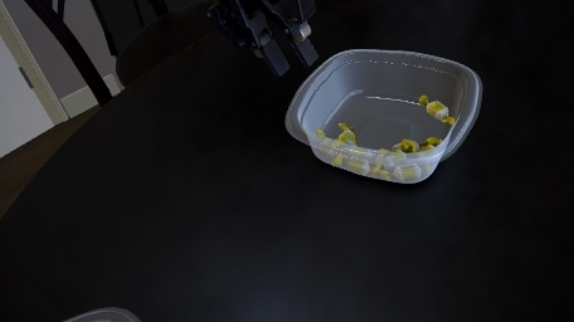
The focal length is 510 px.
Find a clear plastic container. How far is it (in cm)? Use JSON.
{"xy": [326, 102], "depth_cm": 56.8}
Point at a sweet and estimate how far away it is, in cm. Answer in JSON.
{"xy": [434, 108], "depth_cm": 54.0}
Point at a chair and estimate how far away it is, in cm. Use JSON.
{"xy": [150, 45], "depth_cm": 137.7}
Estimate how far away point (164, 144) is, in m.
0.608
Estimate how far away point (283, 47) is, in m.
0.716
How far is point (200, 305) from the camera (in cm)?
43.5
